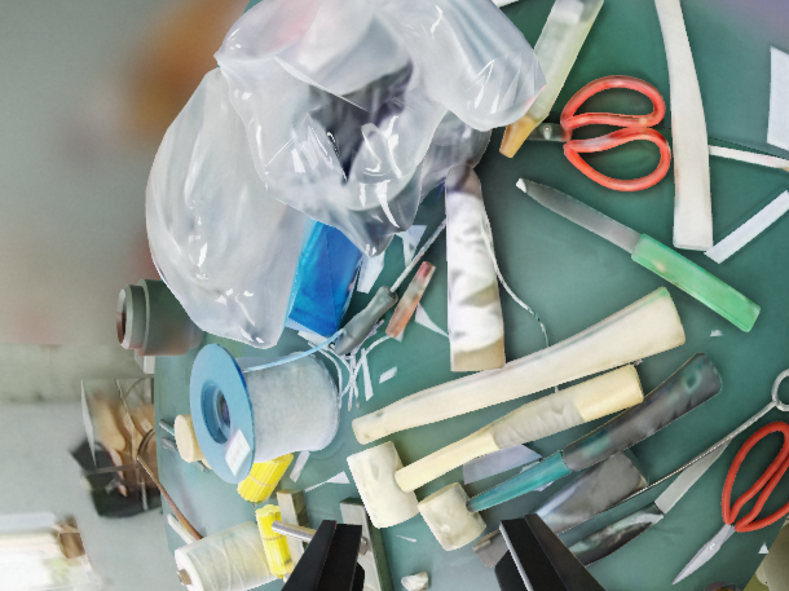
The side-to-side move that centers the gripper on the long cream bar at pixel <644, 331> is 17 cm right.
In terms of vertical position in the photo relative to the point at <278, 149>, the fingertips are further down.
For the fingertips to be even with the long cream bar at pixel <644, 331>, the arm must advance 13 cm.
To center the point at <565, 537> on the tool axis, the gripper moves 14 cm right and 14 cm down.
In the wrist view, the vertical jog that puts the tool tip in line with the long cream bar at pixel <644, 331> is 6 cm up.
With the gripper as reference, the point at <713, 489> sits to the right.
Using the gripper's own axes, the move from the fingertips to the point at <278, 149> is 10 cm left, 19 cm up and 14 cm forward.
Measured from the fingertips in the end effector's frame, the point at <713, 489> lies 24 cm right, 8 cm down and 11 cm forward.
